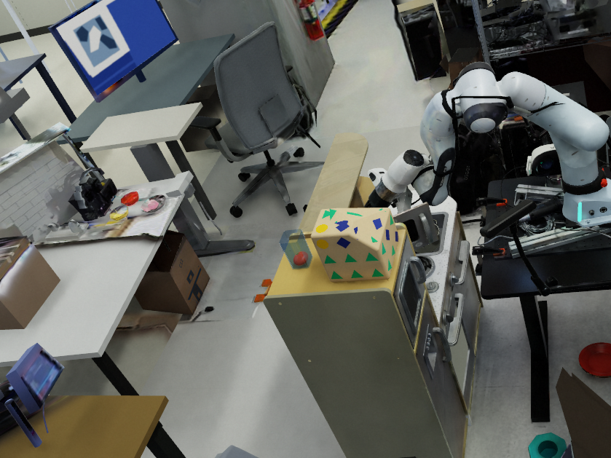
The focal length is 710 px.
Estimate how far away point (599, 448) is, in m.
1.903
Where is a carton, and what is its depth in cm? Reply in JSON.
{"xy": [582, 421], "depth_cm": 197.9}
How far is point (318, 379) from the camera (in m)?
2.224
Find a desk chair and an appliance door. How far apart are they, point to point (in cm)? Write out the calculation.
Desk chair: at (258, 113), depth ≈ 386.0 cm
Appliance door: at (408, 281), depth ≈ 207.7 cm
Difference in the image plane ≈ 106.0 cm
Depth difference = 386.0 - 207.7 = 178.3 cm
Total distance = √(difference in the image plane² + depth difference²) = √(106.0² + 178.3²) = 207.4 cm
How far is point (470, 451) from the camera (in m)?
2.624
